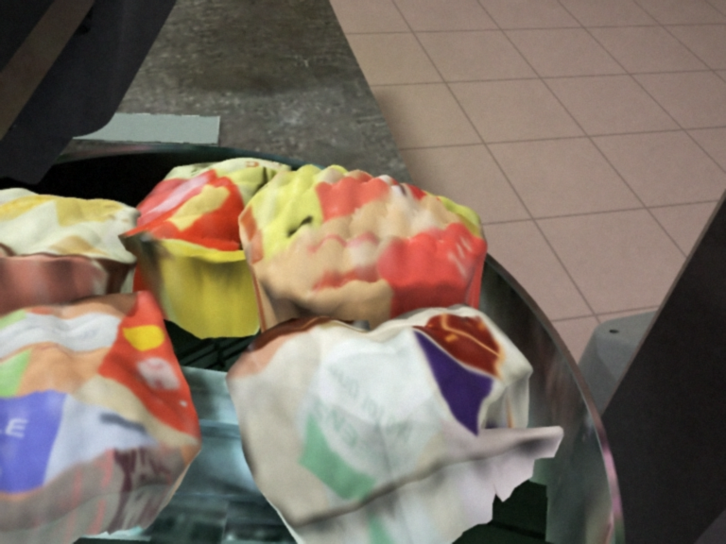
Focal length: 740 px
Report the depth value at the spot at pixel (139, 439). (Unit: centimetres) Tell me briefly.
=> 17 cm or so.
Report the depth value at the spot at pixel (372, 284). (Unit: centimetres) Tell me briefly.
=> 19 cm or so.
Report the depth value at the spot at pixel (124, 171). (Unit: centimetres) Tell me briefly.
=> 26 cm or so.
